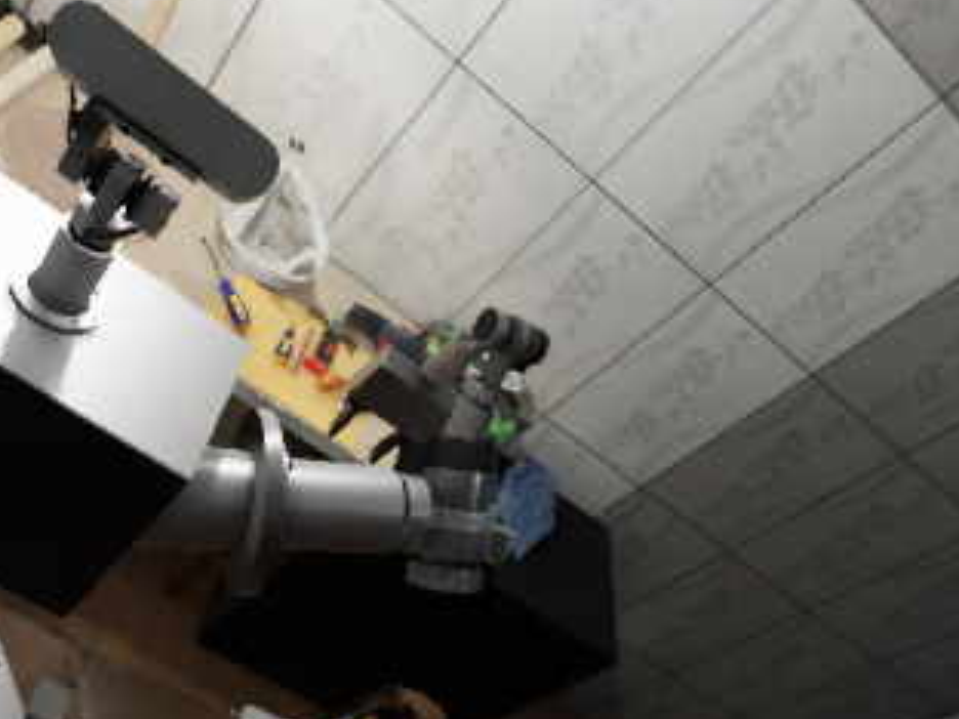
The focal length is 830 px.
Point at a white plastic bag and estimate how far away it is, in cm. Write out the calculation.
Pixel: (275, 268)
Edge pixels: (239, 271), (311, 187)
Apparent size = √((311 - 239)² + (271 - 187)²) = 111 px
Physical size ≈ 19.7 cm
Distance = focal length × physical size / apparent size = 830 × 19.7 / 111 = 147.3 cm
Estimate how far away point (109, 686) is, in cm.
180.7
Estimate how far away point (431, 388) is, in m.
1.129
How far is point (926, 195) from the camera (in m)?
1.441
